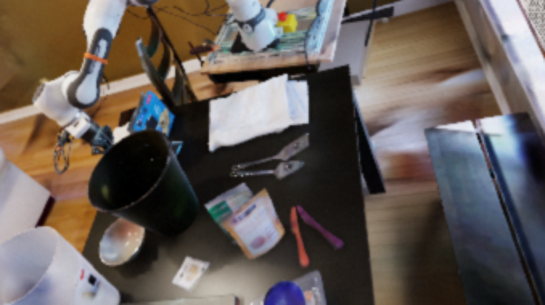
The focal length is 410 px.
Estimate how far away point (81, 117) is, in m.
1.355
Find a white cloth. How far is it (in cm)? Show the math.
Pixel: (272, 113)
Opposite edges: (209, 124), (307, 95)
Apparent span = √((307 - 209)² + (124 - 95)²) = 102 px
Real span ≈ 37.4 cm
Distance = focal length · real span / apparent span = 410 · 37.4 / 102 = 150.3 cm
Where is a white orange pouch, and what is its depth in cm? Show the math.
Pixel: (248, 220)
Opposite edges: (238, 242), (274, 212)
Apparent span = √((274 - 238)² + (242 - 212)²) = 47 px
Real span ≈ 12.1 cm
Distance = focal length · real span / apparent span = 410 · 12.1 / 47 = 105.6 cm
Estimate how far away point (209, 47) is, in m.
1.820
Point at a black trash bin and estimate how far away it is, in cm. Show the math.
Pixel: (127, 185)
Opposite edges: (99, 159), (196, 197)
Apparent span = √((196 - 99)² + (197 - 159)²) = 104 px
Real span ≈ 31.7 cm
Distance = focal length · real span / apparent span = 410 · 31.7 / 104 = 125.0 cm
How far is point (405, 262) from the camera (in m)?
1.678
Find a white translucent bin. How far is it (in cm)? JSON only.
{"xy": [63, 275], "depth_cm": 101.8}
